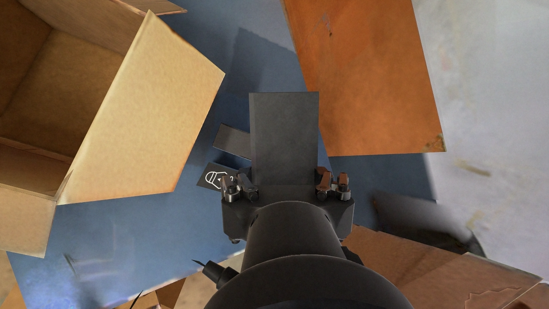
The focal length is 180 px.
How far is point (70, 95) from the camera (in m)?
0.504
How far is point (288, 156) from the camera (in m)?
0.193
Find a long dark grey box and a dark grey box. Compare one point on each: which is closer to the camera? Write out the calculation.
Long dark grey box: at (237, 140), depth ≈ 51.5 cm
Dark grey box: at (272, 148), depth ≈ 19.1 cm
Depths: 19.1 < 51.5
Closer: dark grey box
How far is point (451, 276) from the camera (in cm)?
30.0
